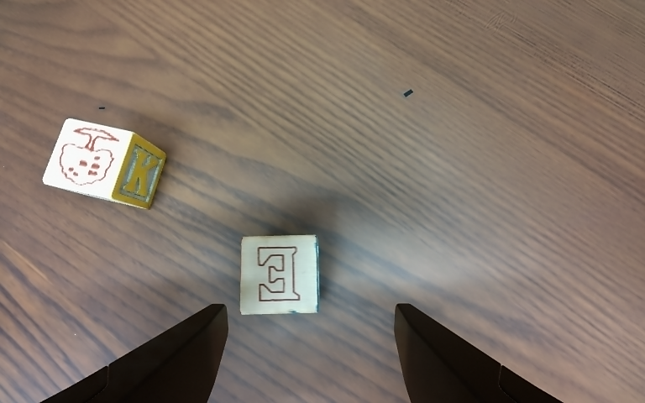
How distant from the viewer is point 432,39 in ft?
0.571

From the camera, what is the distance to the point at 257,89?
0.170m

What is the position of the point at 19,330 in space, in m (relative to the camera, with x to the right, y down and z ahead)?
(-0.141, 0.060, 0.149)

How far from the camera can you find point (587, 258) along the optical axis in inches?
6.02

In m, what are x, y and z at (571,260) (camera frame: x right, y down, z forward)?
(0.119, 0.028, 0.153)

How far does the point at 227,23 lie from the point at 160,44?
0.125 feet

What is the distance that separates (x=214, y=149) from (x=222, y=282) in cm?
6.7

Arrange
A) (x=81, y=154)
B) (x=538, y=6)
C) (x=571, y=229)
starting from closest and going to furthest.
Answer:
1. (x=81, y=154)
2. (x=571, y=229)
3. (x=538, y=6)

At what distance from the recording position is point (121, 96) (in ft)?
0.556

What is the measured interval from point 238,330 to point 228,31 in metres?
0.157

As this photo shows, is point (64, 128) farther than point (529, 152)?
No

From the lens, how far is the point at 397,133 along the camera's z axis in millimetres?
165

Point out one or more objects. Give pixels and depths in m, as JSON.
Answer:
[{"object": "block", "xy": [295, 262], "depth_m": 0.124}]

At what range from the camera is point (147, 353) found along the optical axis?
0.214 feet

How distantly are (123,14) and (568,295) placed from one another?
0.896ft

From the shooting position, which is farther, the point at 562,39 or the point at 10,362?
the point at 562,39

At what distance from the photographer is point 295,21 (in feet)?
0.580

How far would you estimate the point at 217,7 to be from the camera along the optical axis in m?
0.179
